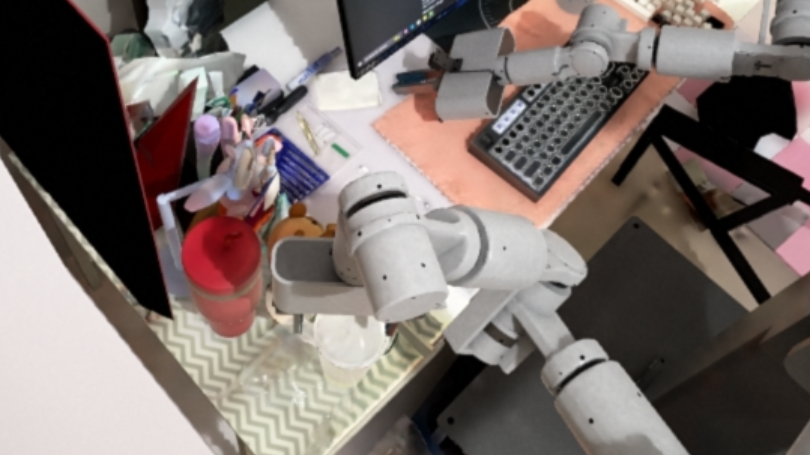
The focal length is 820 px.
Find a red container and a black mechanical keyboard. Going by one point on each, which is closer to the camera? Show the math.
Red container: pixel (214, 287), depth ≈ 95.3 cm
Black mechanical keyboard: pixel (559, 122), depth ≈ 132.3 cm
Depths: 95.3 < 132.3
Closer to the camera: red container
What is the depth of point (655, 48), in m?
1.140
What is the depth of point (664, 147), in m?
1.748
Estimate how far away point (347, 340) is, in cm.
100.0
